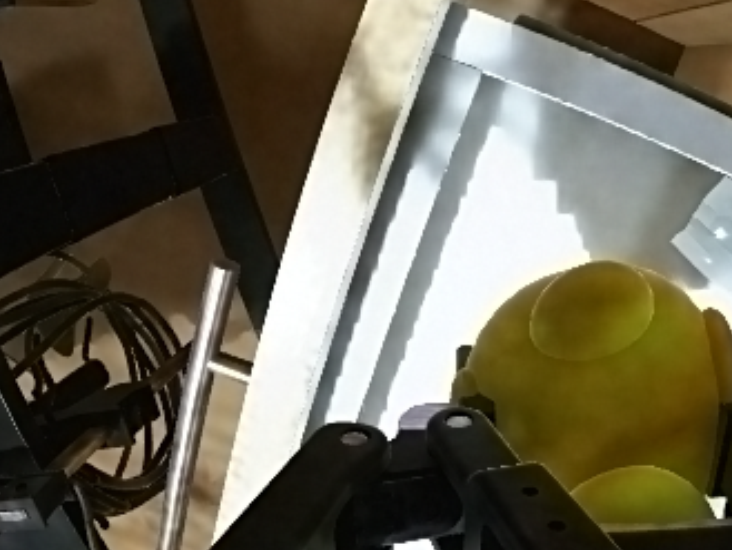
Input: distance from camera to the spot at pixel 450,524? Answer in a sentence.
Output: From the viewpoint of this photo, the spot at pixel 450,524 is 11.8 cm away.
Input: Range to the spot at pixel 577,99? Answer in a sentence.
Output: The estimated depth of the spot at pixel 577,99 from the camera is 19.0 cm.
Input: What's the extra depth of the spot at pixel 350,352 beyond the spot at pixel 610,499? Answer in a sentence.
Output: The depth gap between the spot at pixel 610,499 and the farther spot at pixel 350,352 is 10.9 cm.
Input: Could you tell me how far apart the spot at pixel 454,421 and the spot at pixel 577,99 really are? Answer in a sentence.
Output: A straight line from the spot at pixel 454,421 to the spot at pixel 577,99 would be 11.5 cm long.
Input: Is it more than 9.3 cm from the camera to the spot at pixel 454,421? (yes/no)
Output: yes
Input: From the camera's point of view, is the spot at pixel 141,368 or the spot at pixel 201,143 farther away? Answer in a sentence.
Output: Looking at the spot at pixel 201,143 and the spot at pixel 141,368, the one further back is the spot at pixel 201,143.
Input: If you measured straight from the spot at pixel 141,368 to the spot at pixel 610,499 with a ruler, what would you get? Answer in a sentence.
Output: The estimated distance from the spot at pixel 610,499 to the spot at pixel 141,368 is 44.0 cm.
Input: What is the direct line distance between the spot at pixel 450,524 and the spot at pixel 201,143? Answer in a sentence.
Output: The spot at pixel 450,524 and the spot at pixel 201,143 sit about 75.9 cm from each other.
